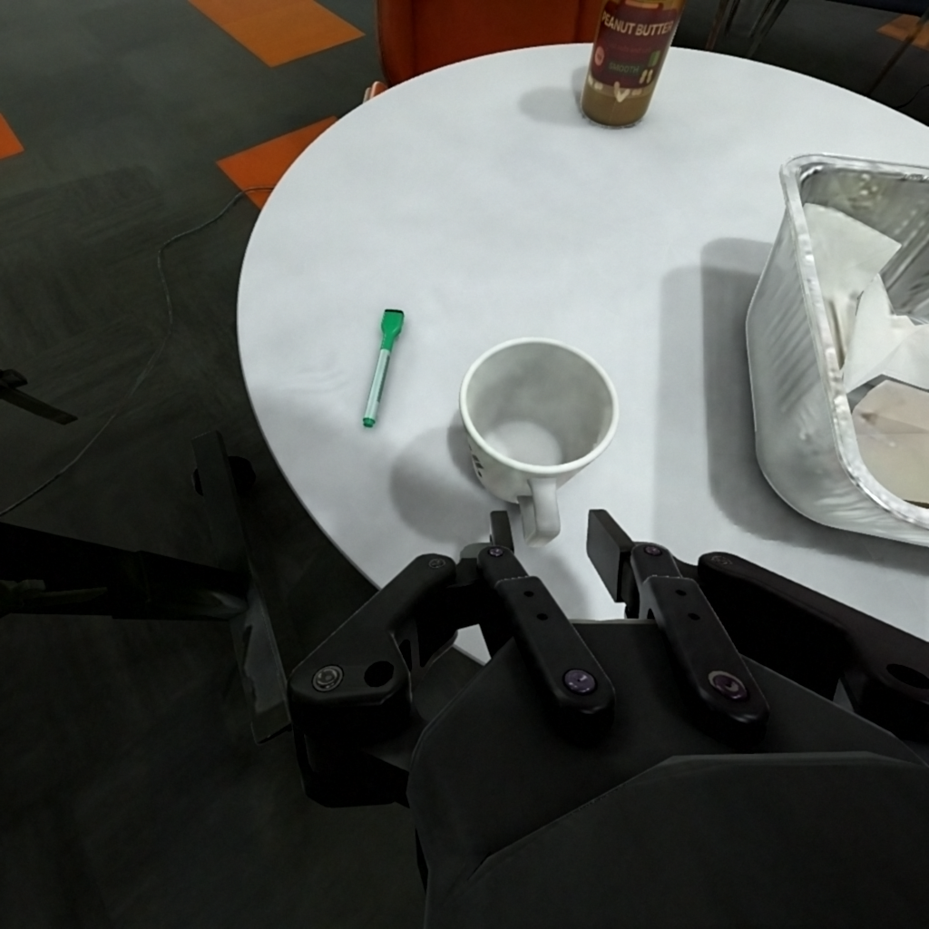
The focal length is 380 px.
How broad is the white cup? Use mm.
The real width of the white cup is roughly 84 millimetres.
Work out how far the peanut butter jar is from the camera's viewpoint. Use mm.
The estimated depth of the peanut butter jar from the camera is 474 millimetres.
distance the green marker @ (376,401) and the peanut butter jar @ (611,98)
Use mm.
The vector from the green marker @ (376,401) to the peanut butter jar @ (611,98) has a length of 497 millimetres.
How far away from the viewer does the green marker @ (376,401) sit? Use mm.
From the lens, the green marker @ (376,401) is about 321 millimetres away.
i need the depth for the white cup
Use mm.
From where the picture was taken, the white cup is about 311 millimetres away.
